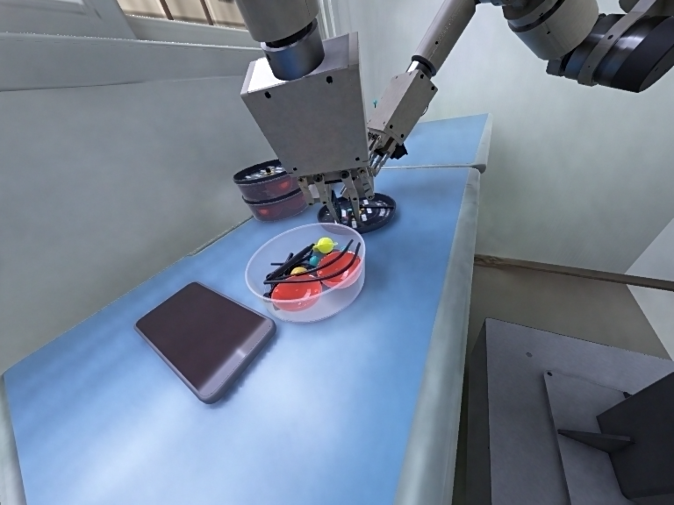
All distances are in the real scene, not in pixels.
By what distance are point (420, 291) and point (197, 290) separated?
0.822 feet

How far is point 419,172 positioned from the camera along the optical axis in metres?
0.45

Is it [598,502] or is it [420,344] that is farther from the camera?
[598,502]

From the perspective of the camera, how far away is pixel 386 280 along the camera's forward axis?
218mm

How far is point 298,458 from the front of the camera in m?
0.12

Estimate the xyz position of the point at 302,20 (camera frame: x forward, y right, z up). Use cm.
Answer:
(10.9, -1.8, 12.2)

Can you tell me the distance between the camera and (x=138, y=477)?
128 mm

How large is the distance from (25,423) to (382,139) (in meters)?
0.47

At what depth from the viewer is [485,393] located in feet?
1.61

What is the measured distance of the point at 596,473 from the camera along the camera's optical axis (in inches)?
14.11

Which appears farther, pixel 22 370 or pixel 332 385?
pixel 22 370

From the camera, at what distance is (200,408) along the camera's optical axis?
0.15 meters

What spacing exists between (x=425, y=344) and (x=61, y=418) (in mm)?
293

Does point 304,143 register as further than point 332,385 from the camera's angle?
Yes

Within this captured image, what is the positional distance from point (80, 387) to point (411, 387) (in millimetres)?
283

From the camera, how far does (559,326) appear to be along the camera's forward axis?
0.85 m

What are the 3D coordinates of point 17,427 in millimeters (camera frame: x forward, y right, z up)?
(167, -256, -140)
